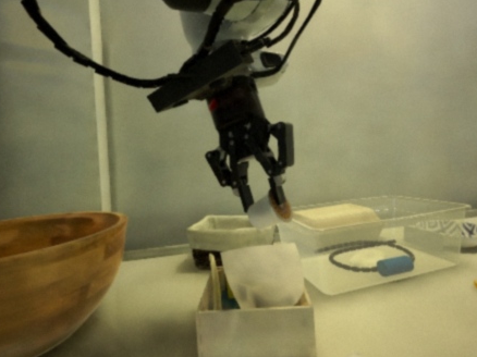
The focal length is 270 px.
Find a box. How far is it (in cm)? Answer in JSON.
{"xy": [241, 344], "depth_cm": 30.2}
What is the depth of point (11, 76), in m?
0.62
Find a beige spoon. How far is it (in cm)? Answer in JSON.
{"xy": [218, 305], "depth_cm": 36.0}
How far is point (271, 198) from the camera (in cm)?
35.3
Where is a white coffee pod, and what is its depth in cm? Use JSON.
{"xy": [261, 213], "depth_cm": 35.7}
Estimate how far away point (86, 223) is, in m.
0.52
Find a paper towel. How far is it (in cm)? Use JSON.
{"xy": [259, 274], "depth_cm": 39.0}
